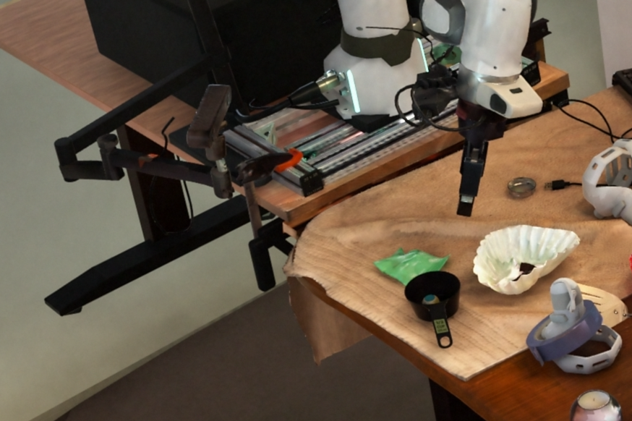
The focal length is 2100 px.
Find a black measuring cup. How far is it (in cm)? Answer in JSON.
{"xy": [447, 287], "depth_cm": 305.0}
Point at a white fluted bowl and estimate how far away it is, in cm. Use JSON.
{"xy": [544, 247], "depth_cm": 310.2}
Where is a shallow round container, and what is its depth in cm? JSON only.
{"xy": [520, 189], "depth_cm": 328.8}
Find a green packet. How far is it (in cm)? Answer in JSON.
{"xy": [413, 268], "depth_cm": 311.9}
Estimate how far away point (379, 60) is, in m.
3.50
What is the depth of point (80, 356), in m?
4.56
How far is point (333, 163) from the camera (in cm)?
346.7
